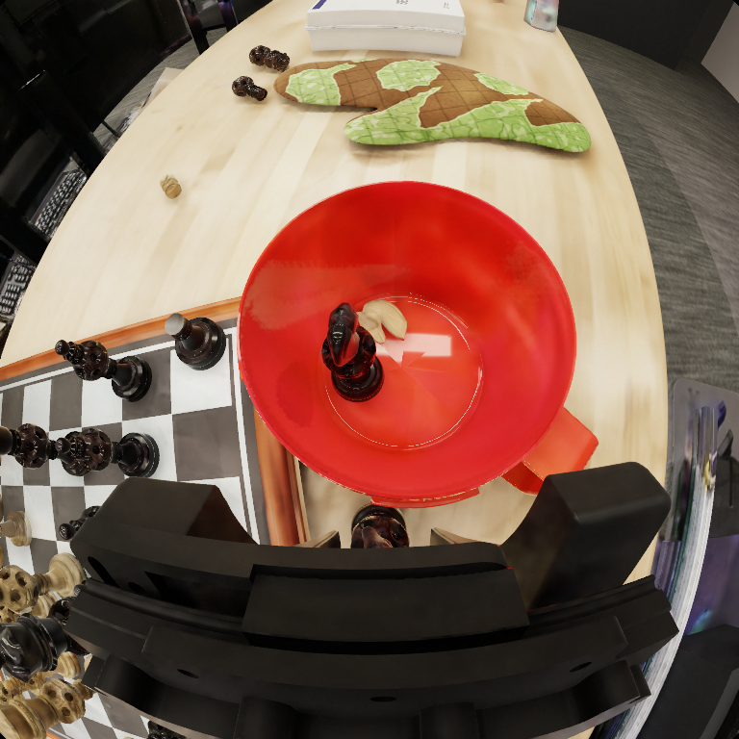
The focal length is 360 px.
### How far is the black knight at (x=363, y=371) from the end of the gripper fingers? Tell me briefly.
Around 7.6 cm to the black knight at (x=363, y=371).

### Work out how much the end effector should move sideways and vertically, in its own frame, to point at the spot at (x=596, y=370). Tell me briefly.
You'd move 14.4 cm right and 4.4 cm up.

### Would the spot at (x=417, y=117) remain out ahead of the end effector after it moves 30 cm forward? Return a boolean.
False

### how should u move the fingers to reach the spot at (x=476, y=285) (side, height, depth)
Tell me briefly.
Should be 5.2 cm right, 9.4 cm up and 9.0 cm forward.

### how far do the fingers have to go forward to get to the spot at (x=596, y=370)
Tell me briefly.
8.7 cm or so.

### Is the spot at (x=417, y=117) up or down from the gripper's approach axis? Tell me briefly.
The gripper should go up.

